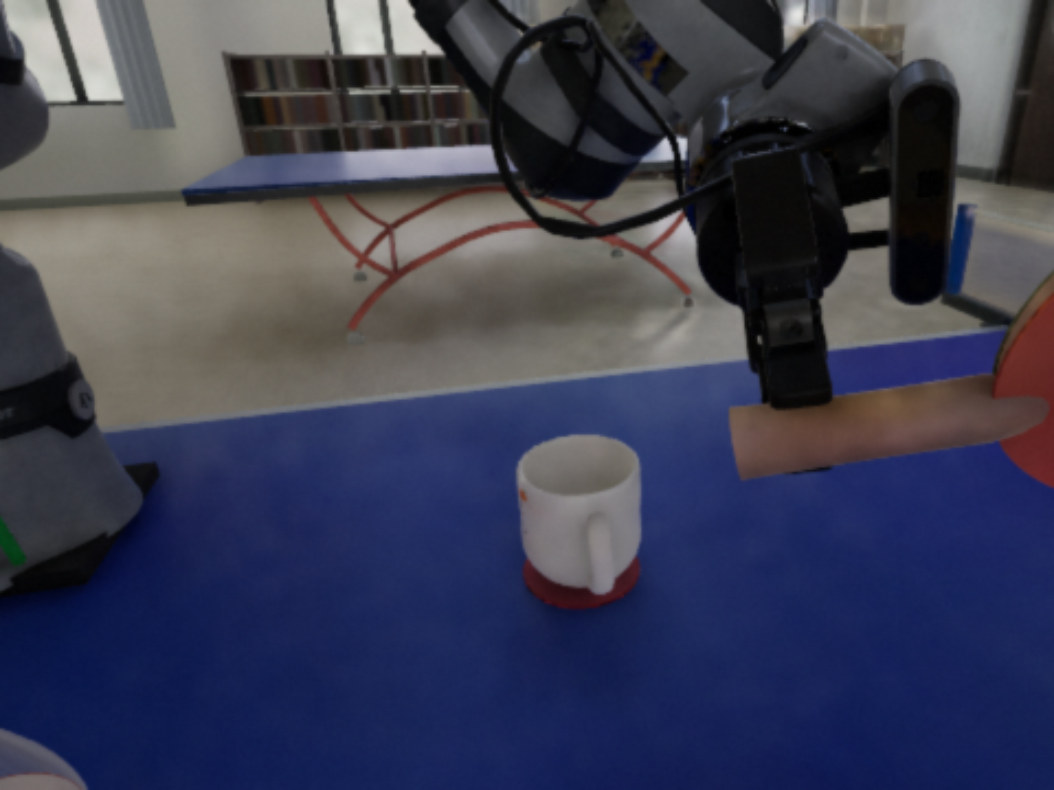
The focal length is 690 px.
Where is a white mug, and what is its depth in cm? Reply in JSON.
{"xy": [576, 499], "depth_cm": 46.3}
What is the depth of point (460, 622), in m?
0.489
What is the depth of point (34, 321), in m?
0.521
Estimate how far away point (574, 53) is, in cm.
40.7
